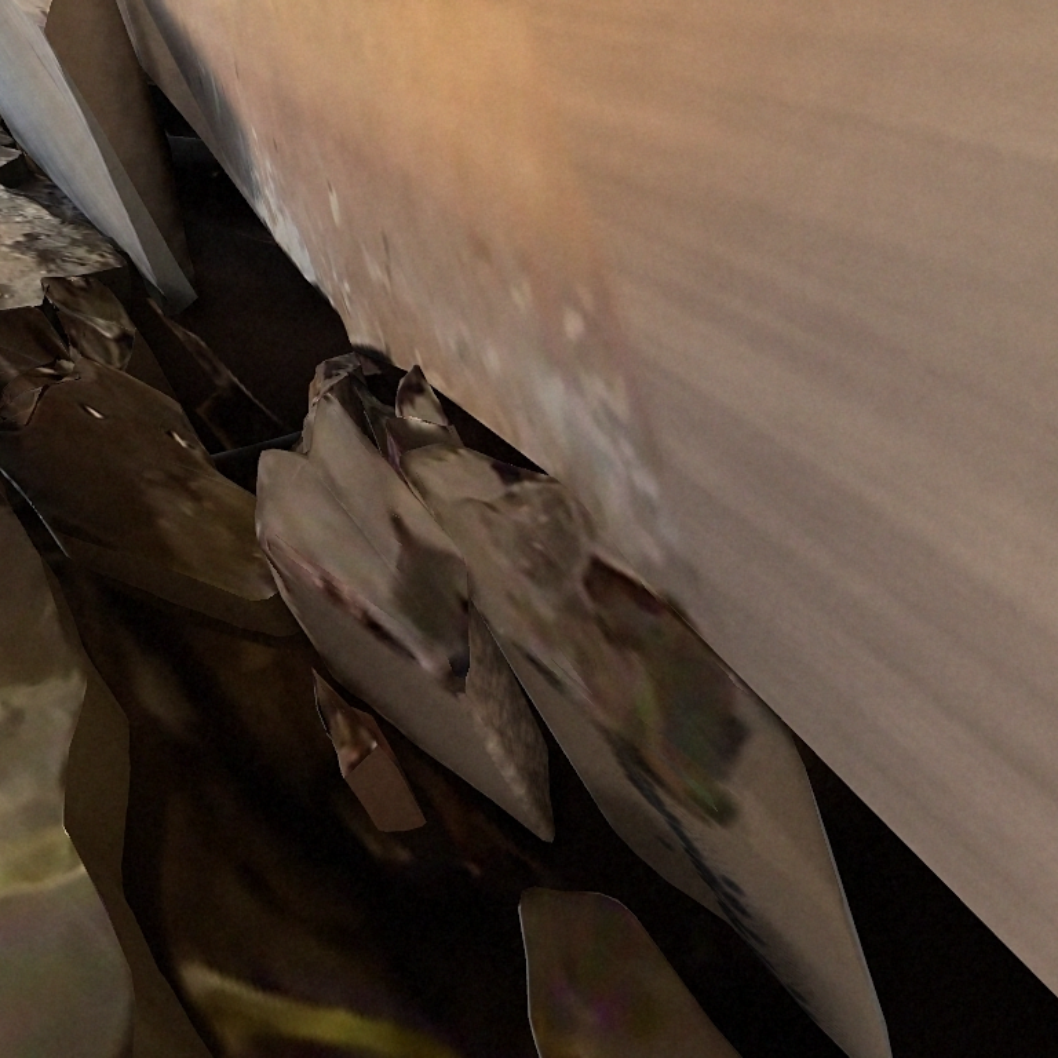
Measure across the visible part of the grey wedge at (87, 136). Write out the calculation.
Actual size: about 12.6 cm
Endpoints: (39, 166), (152, 99)
Size in pixels = sqrt((152 - 39)^2 + (166 - 99)^2) = 131 px
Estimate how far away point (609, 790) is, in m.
0.198
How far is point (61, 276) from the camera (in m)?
0.350
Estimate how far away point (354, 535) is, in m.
0.187
